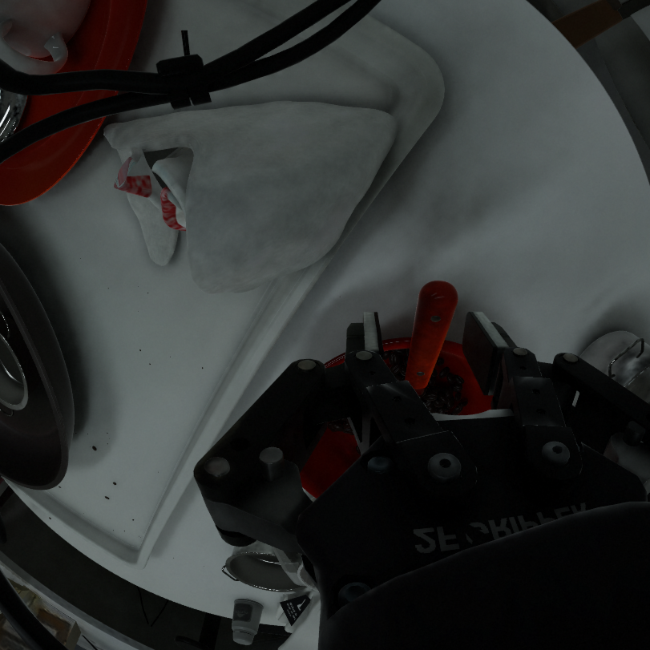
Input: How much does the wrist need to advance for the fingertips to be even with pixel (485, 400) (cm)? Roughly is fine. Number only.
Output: 6
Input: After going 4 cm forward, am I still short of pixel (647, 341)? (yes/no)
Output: yes
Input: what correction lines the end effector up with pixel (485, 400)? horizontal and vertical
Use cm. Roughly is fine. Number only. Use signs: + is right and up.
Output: (+6, -9)
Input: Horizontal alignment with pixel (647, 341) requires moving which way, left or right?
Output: right
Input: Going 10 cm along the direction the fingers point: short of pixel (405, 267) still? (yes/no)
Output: no
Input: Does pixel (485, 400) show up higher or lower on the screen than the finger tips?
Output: lower
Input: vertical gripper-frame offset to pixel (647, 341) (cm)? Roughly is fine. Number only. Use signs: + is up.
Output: -7
